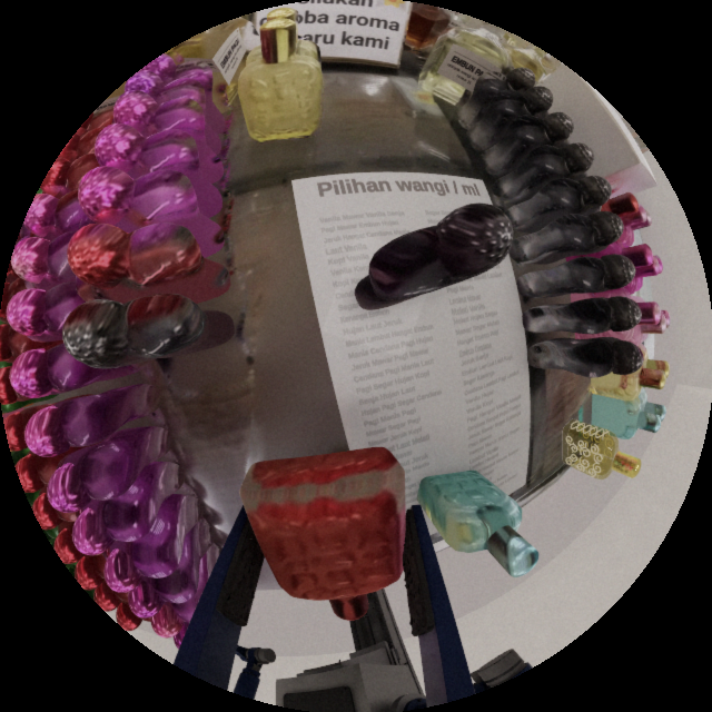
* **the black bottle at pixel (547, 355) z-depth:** 169 mm
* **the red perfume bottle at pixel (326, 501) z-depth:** 71 mm
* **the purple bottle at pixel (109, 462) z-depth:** 78 mm
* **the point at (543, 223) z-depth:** 158 mm
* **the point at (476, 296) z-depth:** 180 mm
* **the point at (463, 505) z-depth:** 137 mm
